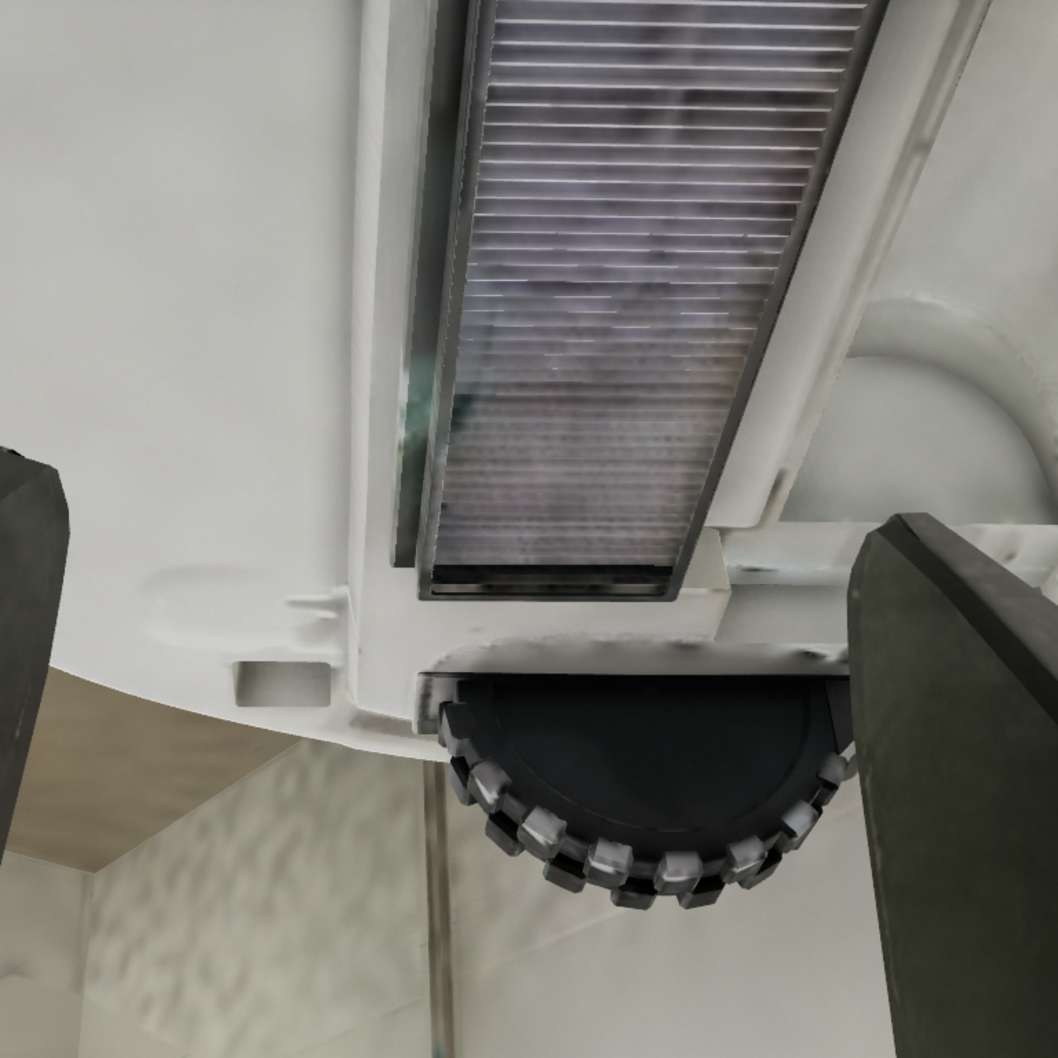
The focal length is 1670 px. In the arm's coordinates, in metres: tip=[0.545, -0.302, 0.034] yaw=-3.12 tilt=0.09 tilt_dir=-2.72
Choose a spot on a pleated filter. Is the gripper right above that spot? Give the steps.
Pleated filter: at (543, 376)
Where the gripper would land: (433, 32)
Offset right in the image ≈ 0.016 m
Offset up in the image ≈ -0.050 m
Image right, in the arm's axes = (cos(yaw), sin(yaw)) = (cos(-3.12), sin(-3.12)) = (-1.000, -0.022)
Image up, in the arm's axes = (-sin(yaw), cos(yaw)) = (0.022, -1.000)
Move = offset right × image right + offset up × image up = 0.016 × (-1.000, -0.022) + (-0.050) × (0.022, -1.000) = (-0.017, 0.050) m
Goal = tip + move = (0.545, -0.302) + (-0.017, 0.050) = (0.528, -0.252) m
Length of the move = √((-0.017)² + 0.050²) = 0.053 m
Lined up (within 0.02 m)? 0.053 ≥ 0.02, so no
